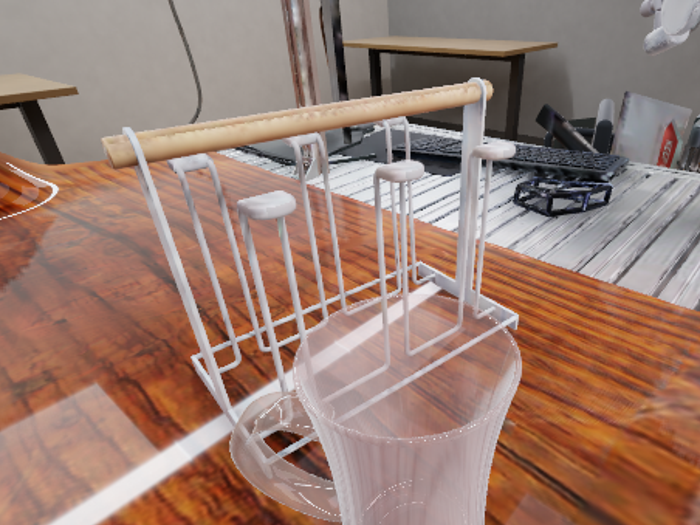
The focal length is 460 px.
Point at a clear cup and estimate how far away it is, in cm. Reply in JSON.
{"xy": [443, 394], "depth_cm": 22.4}
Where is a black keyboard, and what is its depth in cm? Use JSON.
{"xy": [525, 158], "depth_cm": 76.0}
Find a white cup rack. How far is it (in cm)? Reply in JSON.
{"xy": [147, 146], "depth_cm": 21.7}
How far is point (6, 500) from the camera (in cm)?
27.0
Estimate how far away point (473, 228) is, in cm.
39.1
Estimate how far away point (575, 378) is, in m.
0.348
